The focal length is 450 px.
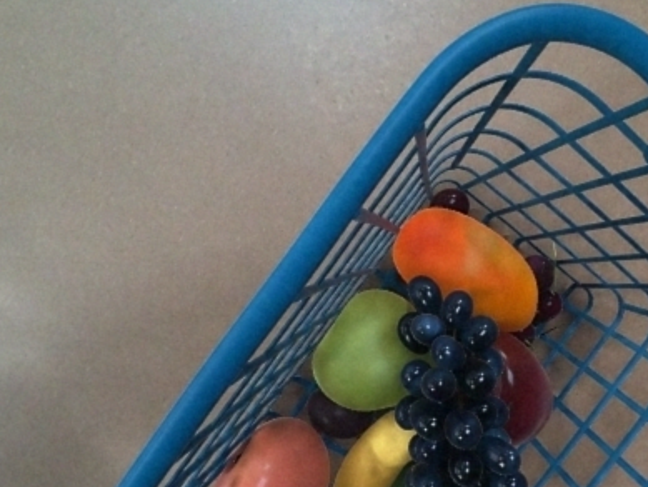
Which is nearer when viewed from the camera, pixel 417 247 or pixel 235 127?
pixel 417 247

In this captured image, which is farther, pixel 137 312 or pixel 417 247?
pixel 137 312

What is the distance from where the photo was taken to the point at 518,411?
9.29 inches

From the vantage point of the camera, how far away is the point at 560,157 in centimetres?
29.1

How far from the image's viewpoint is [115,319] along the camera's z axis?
12.59 inches

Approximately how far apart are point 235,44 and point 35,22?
98 millimetres

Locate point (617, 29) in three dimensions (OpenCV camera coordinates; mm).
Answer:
(85, -63, 118)

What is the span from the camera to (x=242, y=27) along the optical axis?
0.29 meters

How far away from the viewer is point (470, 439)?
182mm

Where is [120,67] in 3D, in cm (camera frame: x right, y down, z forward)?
(-10.5, -9.6, 29.8)

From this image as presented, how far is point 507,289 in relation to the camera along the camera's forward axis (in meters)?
0.25

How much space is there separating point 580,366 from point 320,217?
24.2 centimetres

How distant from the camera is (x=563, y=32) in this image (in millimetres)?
121

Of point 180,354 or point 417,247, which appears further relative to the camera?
point 180,354

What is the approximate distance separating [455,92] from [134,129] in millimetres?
192

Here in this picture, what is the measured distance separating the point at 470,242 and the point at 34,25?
26.0 centimetres

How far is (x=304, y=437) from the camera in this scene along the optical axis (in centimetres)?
27.2
